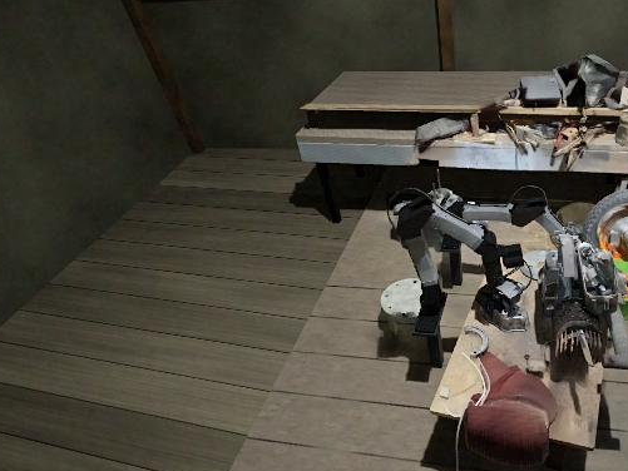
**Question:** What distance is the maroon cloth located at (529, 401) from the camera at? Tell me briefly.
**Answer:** Somewhere near 115 cm.

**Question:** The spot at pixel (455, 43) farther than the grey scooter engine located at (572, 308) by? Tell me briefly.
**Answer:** Looks like 152 cm.

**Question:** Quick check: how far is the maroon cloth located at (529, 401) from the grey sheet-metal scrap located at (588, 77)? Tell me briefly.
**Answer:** approx 128 cm

